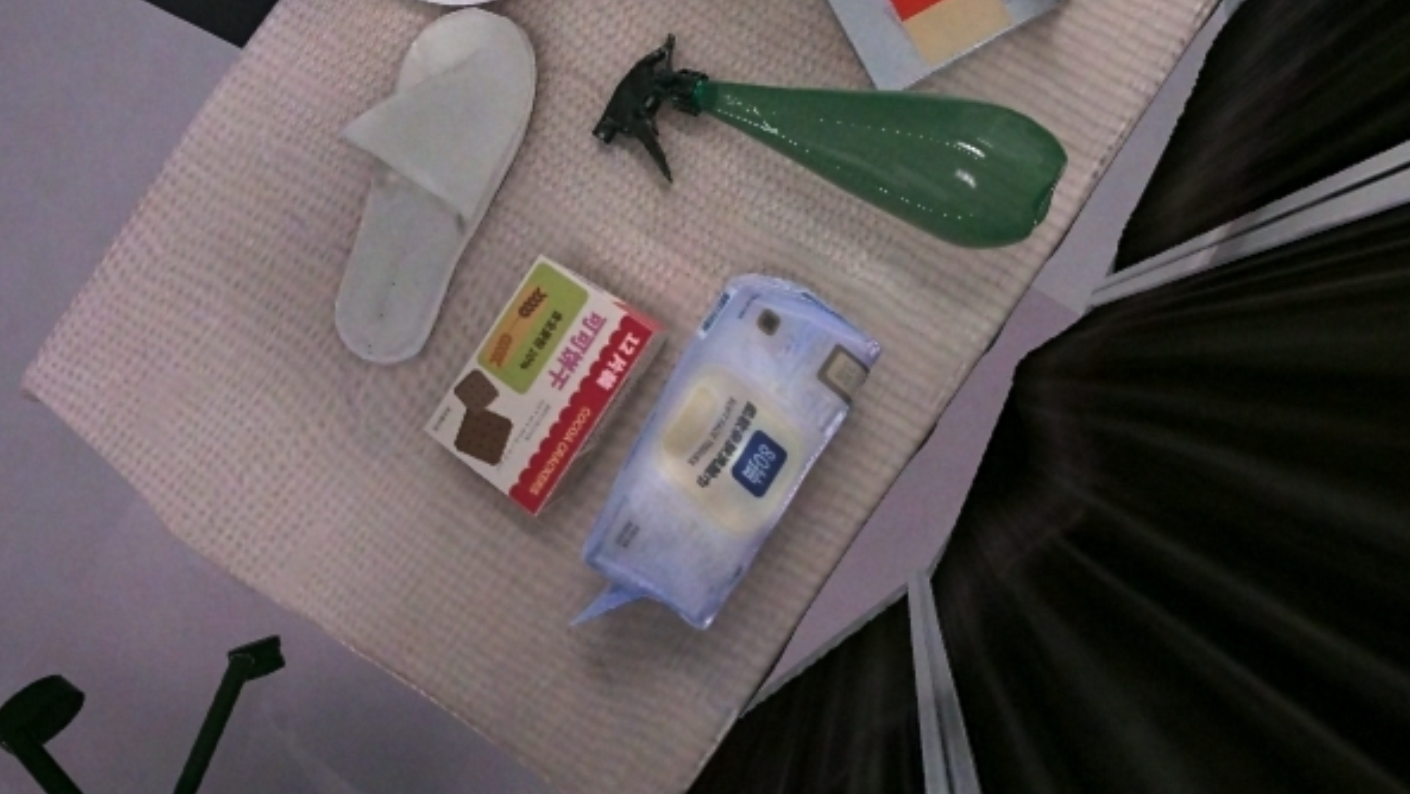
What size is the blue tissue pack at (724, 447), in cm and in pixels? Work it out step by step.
Real size ≈ 20.8 cm
Endpoints: (634, 598), (815, 297)
Size in pixels = √((815 - 634)² + (598 - 297)²) = 351 px
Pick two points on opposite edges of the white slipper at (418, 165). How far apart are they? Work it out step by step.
Real size ≈ 26.3 cm
Endpoints: (338, 332), (492, 13)
Size in pixels = √((492 - 338)² + (332 - 13)²) = 354 px
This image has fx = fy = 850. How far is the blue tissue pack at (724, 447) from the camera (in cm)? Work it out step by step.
Distance = focal length · real size / size in pixels = 850 · 20.8 / 351 = 50.4 cm
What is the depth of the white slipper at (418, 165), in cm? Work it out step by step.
Distance = focal length · real size / size in pixels = 850 · 26.3 / 354 = 63.1 cm
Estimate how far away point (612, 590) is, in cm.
52.5
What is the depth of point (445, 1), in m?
0.63
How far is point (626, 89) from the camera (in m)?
0.61
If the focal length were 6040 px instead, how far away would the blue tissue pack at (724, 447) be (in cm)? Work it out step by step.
Distance = focal length · real size / size in pixels = 6040 · 20.8 / 351 = 357.9 cm
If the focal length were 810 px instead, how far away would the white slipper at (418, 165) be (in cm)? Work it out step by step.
Distance = focal length · real size / size in pixels = 810 · 26.3 / 354 = 60.2 cm
